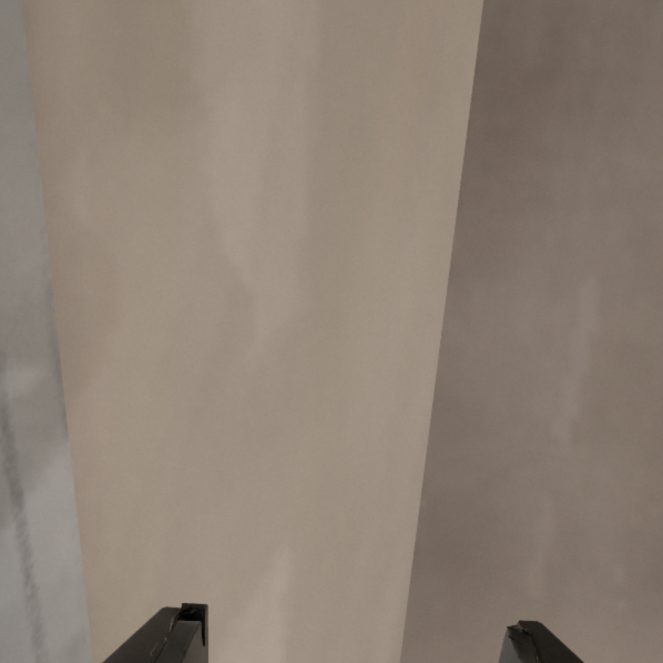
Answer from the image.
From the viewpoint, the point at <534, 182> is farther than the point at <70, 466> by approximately 31 centimetres.
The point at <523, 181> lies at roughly 42 centimetres from the camera.
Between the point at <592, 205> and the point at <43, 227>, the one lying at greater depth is the point at <592, 205>.
